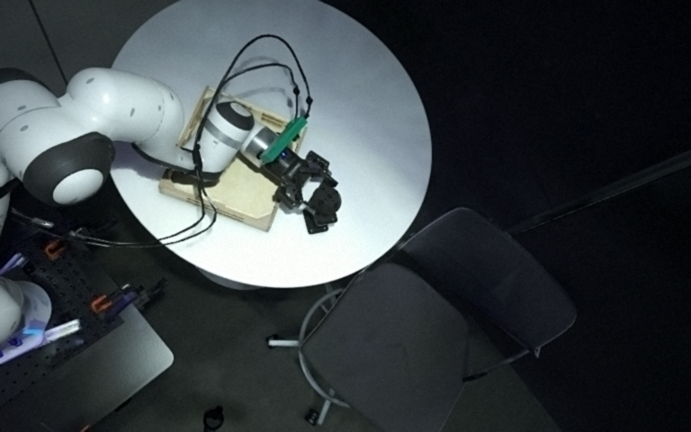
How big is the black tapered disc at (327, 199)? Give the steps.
Actual size ≈ 7.0 cm
Opposite edges: (312, 199), (341, 199)
Size in the image = 341 - 312 = 29 px
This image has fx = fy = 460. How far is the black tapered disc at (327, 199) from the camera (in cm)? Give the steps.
Distance = focal length · actual size / size in the image = 460 · 7.0 / 29 = 111.0 cm
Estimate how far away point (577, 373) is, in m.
2.072
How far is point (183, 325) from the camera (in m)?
2.036
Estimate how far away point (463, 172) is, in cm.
193.5
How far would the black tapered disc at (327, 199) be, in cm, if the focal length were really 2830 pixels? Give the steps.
Distance = focal length · actual size / size in the image = 2830 · 7.0 / 29 = 683.1 cm
